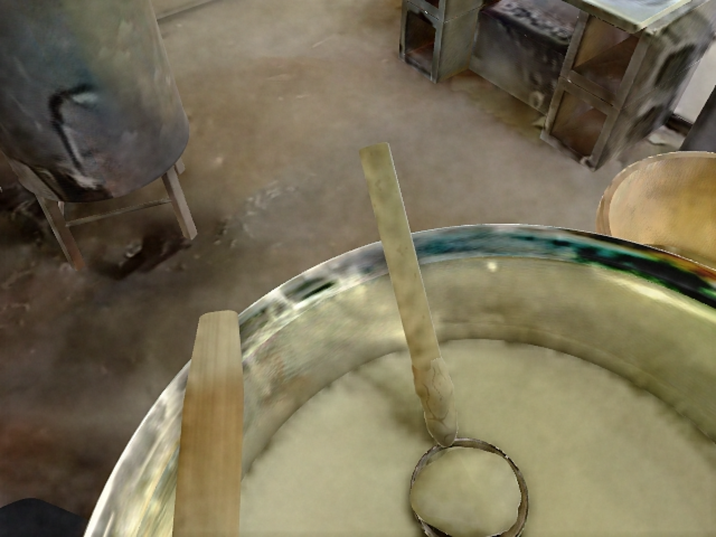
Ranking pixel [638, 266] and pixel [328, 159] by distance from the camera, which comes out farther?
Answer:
Pixel [328, 159]
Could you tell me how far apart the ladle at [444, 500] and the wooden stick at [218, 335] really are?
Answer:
224 millimetres
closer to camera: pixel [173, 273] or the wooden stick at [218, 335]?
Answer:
The wooden stick at [218, 335]
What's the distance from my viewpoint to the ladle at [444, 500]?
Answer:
453 millimetres
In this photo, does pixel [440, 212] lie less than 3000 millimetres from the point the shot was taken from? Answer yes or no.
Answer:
Yes
